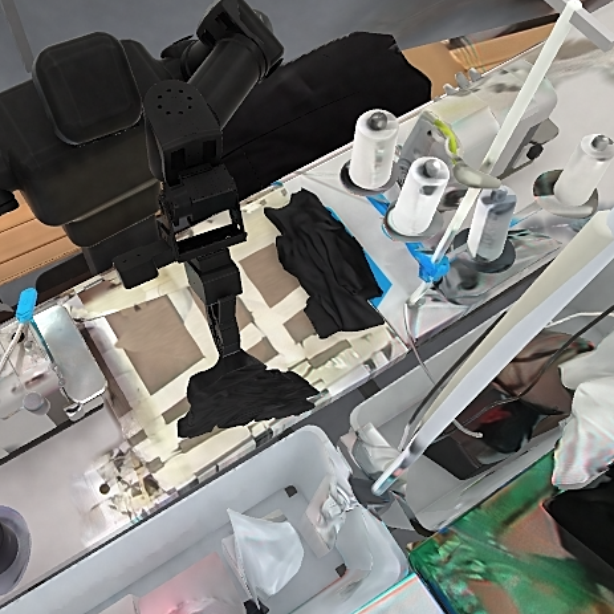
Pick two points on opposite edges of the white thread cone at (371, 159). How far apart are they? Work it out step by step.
Actual size ≈ 16.1 cm
Edges: (367, 188), (380, 110)
Size in pixels = √((380 − 367)² + (188 − 110)²) = 79 px
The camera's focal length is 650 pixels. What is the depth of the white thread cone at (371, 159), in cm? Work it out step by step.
Distance = focal length × actual size ÷ size in pixels = 650 × 16.1 ÷ 79 = 132.5 cm
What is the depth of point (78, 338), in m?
1.31
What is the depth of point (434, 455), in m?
1.65
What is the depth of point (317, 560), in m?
1.59
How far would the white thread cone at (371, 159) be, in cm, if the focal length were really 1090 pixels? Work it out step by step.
Distance = focal length × actual size ÷ size in pixels = 1090 × 16.1 ÷ 79 = 222.1 cm
